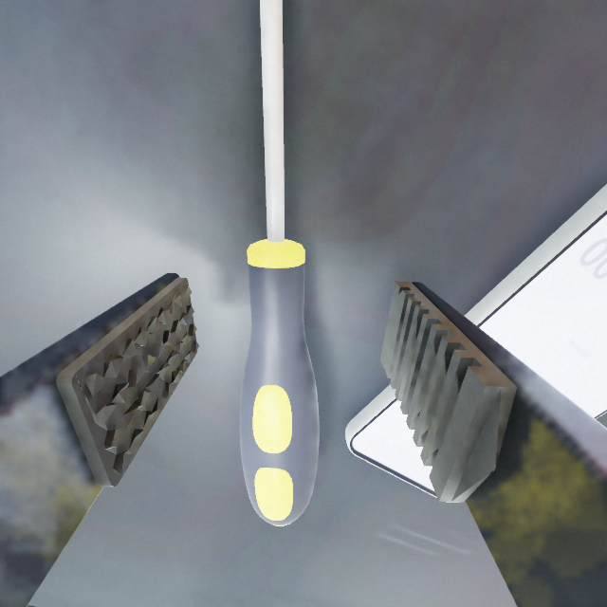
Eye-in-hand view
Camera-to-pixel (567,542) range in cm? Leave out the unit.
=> 2.8
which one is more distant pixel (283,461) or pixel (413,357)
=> pixel (283,461)
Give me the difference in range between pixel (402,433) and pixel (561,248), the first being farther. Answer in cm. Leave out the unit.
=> 3.0
